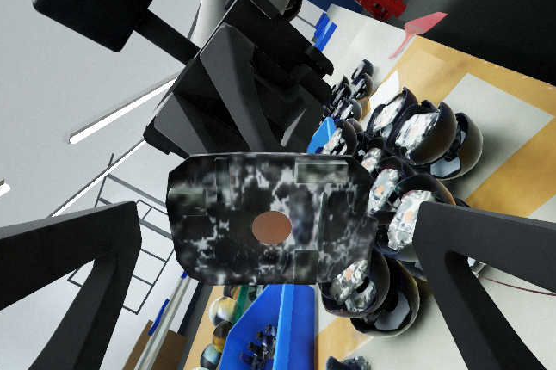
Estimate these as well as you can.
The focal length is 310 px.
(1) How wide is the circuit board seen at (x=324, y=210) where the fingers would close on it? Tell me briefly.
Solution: It measures about 5.8 cm.
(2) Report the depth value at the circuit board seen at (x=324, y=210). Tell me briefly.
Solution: Roughly 8.4 cm from the viewpoint.
